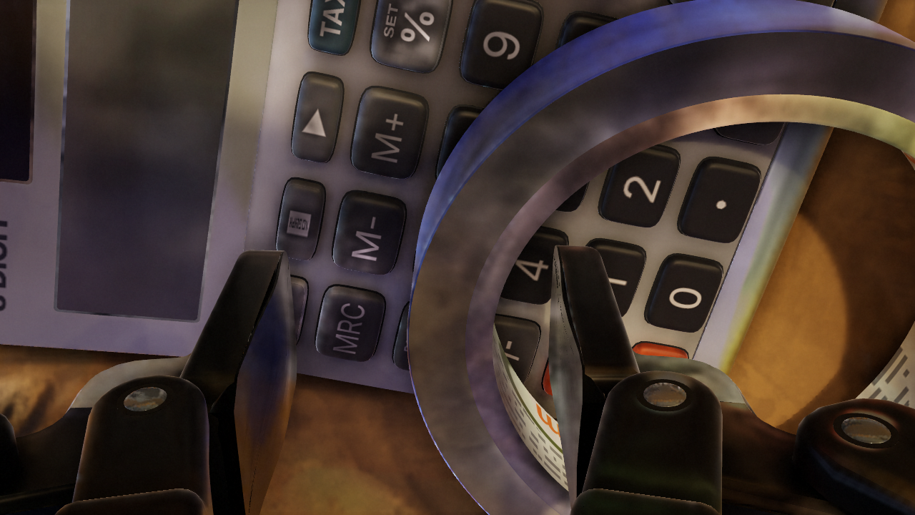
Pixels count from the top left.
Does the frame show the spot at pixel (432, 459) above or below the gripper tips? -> The spot at pixel (432, 459) appears below the gripper tips in the frame.
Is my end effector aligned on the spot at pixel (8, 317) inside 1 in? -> no
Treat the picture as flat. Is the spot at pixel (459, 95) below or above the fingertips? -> The spot at pixel (459, 95) appears above the fingertips in the picture.
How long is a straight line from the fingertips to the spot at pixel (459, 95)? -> From the fingertips, the distance to the spot at pixel (459, 95) comes to 1.4 in.
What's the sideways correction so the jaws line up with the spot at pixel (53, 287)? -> The off-center distance of the spot at pixel (53, 287) from the gripper centerline is 2.4 in left.
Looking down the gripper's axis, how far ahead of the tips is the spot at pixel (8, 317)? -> Measured along the approach axis, the fingertips are short of the spot at pixel (8, 317) by 0.5 in.
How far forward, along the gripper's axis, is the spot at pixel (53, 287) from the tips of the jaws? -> The fingertips would draw level with the spot at pixel (53, 287) after a forward move of 0.5 in.
